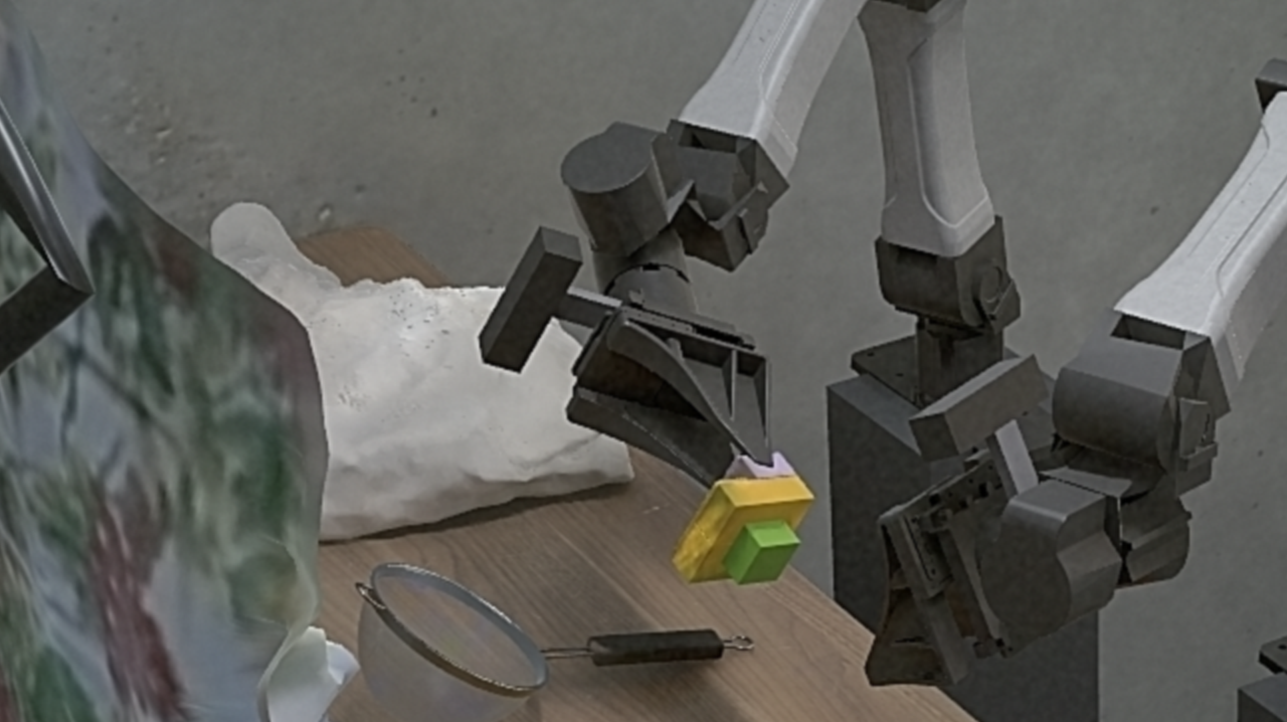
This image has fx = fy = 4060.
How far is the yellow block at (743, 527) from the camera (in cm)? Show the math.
True span ~ 6.3 cm
Edge pixels: (743, 477), (743, 584)
Span in pixels = 584 - 477 = 107 px
Distance = focal length * true span / span in pixels = 4060 * 6.3 / 107 = 239.0 cm
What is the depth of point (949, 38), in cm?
269.8
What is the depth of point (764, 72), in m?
2.544
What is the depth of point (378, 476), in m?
2.704
